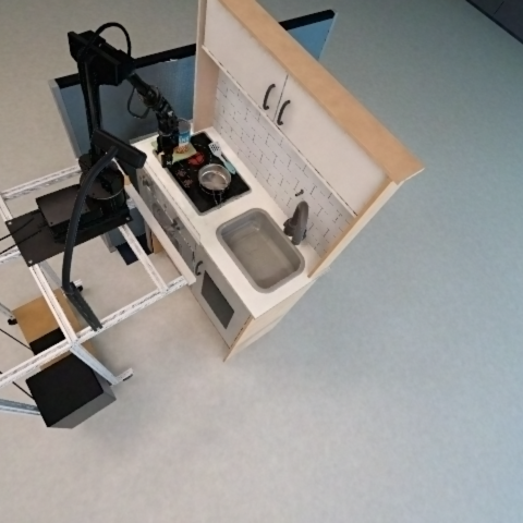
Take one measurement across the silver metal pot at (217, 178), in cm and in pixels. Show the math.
True size ≈ 9.7 cm
Opposite edges: (198, 172), (227, 186)
Size in pixels = √((227 - 198)² + (186 - 172)²) = 32 px
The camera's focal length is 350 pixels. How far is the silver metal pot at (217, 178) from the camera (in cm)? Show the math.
Depth = focal length · true size / size in pixels = 350 · 9.7 / 32 = 106.1 cm
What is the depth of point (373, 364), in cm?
161.9
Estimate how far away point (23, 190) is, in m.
0.910
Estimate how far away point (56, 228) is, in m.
0.798
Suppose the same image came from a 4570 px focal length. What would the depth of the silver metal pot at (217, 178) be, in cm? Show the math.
Depth = focal length · true size / size in pixels = 4570 · 9.7 / 32 = 1385.3 cm
